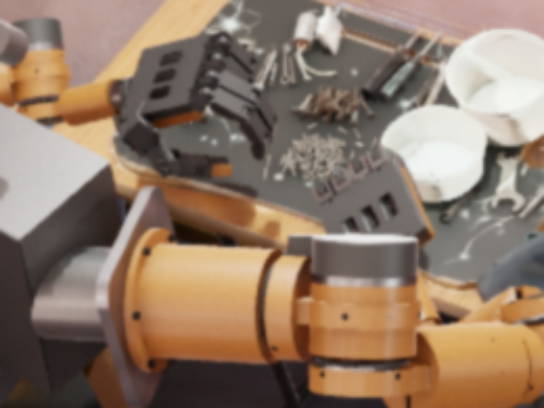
[request] How far does the camera sit from the white bucket at (501, 88)? Report lengths in m.
[reply] roughly 4.70 meters
[request] How far does the camera sit from the silver wrench at (509, 168)? Report lengths in m.
[reply] roughly 4.59 meters
[request] How far does the camera sit from the black screwdriver at (379, 74)? Report lengths in m.
[reply] roughly 4.74 meters
